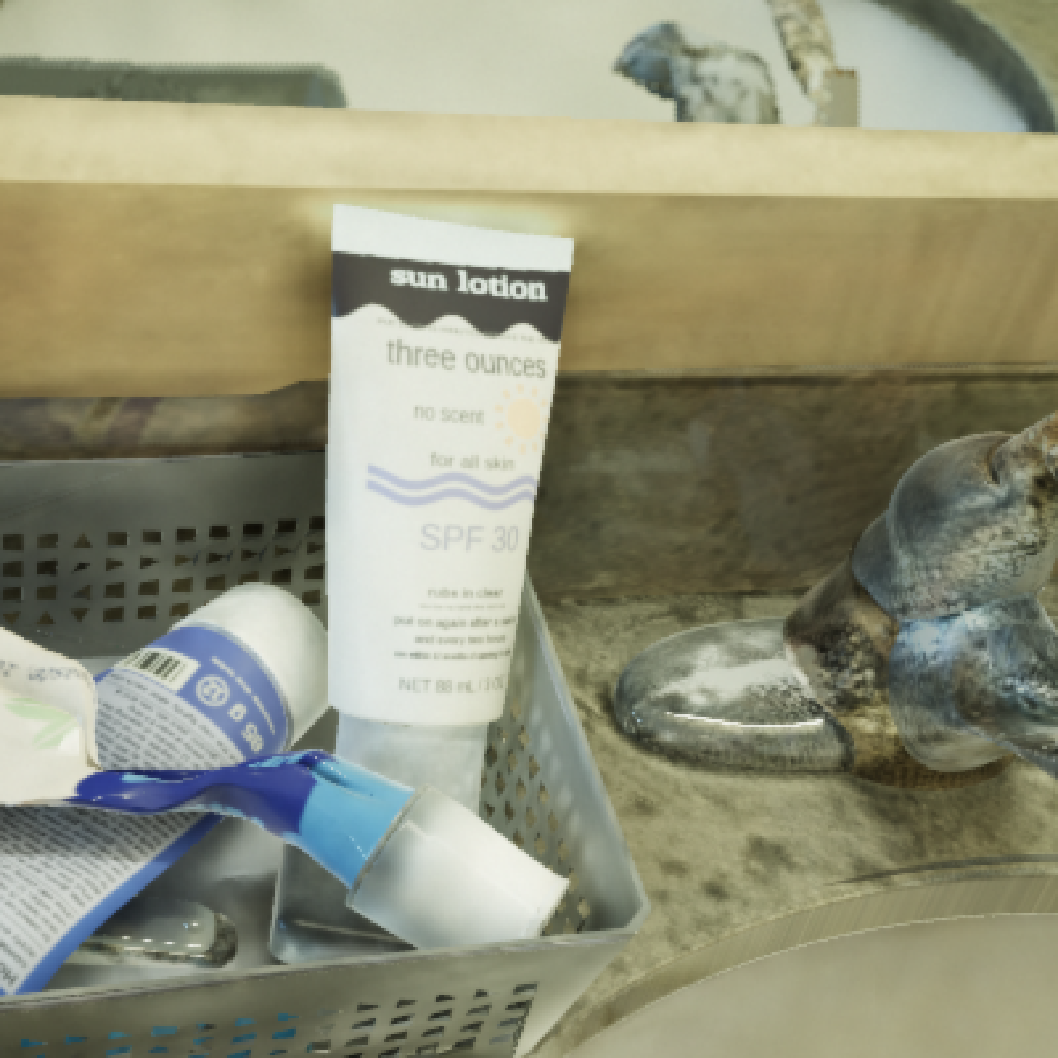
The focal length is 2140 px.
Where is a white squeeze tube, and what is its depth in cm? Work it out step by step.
Pixel: (411, 374)
Endpoints: (387, 724), (454, 225)
Size in pixels = √((454 - 387)² + (724 - 225)²) = 503 px
True size ≈ 11.5 cm
Depth = focal length · true size / size in pixels = 2140 · 11.5 / 503 = 48.9 cm
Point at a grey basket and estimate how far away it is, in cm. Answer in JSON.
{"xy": [445, 1022], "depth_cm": 44.7}
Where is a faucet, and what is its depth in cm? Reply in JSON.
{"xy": [935, 548], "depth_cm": 52.4}
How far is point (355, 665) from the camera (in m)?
0.48
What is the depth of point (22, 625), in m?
0.53
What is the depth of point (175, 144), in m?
0.47
